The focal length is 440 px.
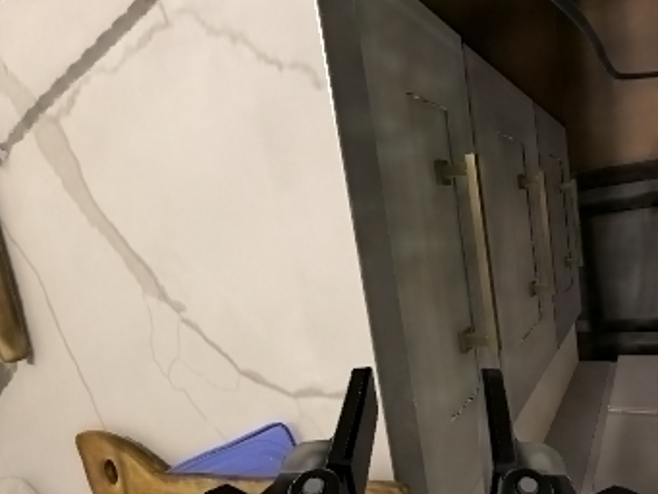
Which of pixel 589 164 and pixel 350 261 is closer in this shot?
pixel 350 261

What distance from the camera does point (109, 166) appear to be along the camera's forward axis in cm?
32.3

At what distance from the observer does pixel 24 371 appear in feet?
1.445

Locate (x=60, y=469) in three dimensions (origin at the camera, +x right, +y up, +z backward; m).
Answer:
(-0.209, -0.194, -0.430)

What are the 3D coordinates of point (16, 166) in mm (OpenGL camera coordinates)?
(-204, 51, -393)

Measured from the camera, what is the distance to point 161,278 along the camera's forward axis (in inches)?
12.06

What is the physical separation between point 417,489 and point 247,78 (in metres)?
0.228

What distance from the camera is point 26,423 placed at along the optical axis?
455 millimetres

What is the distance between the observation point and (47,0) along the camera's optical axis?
1.109ft

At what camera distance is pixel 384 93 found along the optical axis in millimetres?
283

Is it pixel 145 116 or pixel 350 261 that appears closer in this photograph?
pixel 350 261

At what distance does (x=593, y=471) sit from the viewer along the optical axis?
0.467m

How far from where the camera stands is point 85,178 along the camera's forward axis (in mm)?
341

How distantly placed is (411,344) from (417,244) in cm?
6.8

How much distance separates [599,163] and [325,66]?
0.915 metres

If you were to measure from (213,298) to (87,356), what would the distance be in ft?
0.493
